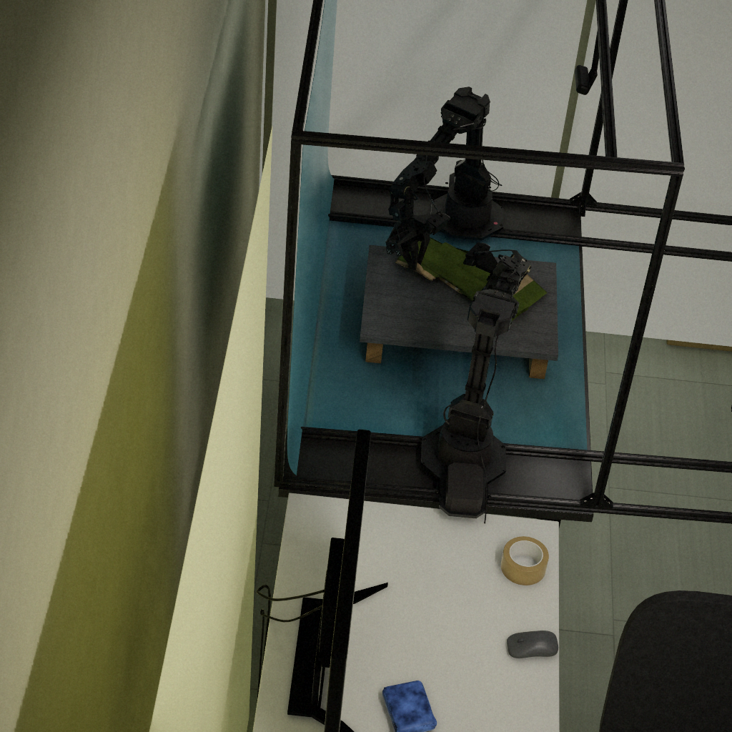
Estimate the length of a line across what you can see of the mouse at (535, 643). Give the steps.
Real span ≈ 10.9 cm
Edge pixels: (507, 645), (557, 642)
Span in the image = √((557 − 507)² + (645 − 642)²) = 50 px
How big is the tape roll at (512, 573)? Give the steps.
Real span ≈ 11.5 cm
Edge pixels: (520, 584), (529, 537)
Span in the image = √((529 − 520)² + (584 − 537)²) = 48 px
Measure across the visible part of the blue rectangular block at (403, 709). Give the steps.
Real span ≈ 8.9 cm
Edge pixels: (388, 715), (428, 701)
Span in the image = √((428 − 388)² + (715 − 701)²) = 42 px
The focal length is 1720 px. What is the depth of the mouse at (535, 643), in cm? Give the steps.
Depth = focal length × real span / span in the image = 1720 × 10.9 / 50 = 375.0 cm
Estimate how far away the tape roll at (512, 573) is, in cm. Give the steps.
Depth = focal length × real span / span in the image = 1720 × 11.5 / 48 = 412.1 cm
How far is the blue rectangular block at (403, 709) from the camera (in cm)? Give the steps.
Depth = focal length × real span / span in the image = 1720 × 8.9 / 42 = 364.5 cm
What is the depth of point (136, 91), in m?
2.80
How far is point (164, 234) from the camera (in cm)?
331.1
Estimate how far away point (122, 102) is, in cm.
267.0
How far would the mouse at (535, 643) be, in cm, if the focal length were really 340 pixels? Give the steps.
Depth = focal length × real span / span in the image = 340 × 10.9 / 50 = 74.1 cm
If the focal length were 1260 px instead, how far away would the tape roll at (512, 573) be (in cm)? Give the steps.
Depth = focal length × real span / span in the image = 1260 × 11.5 / 48 = 301.9 cm
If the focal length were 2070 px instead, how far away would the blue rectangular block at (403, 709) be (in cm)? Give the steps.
Depth = focal length × real span / span in the image = 2070 × 8.9 / 42 = 438.6 cm
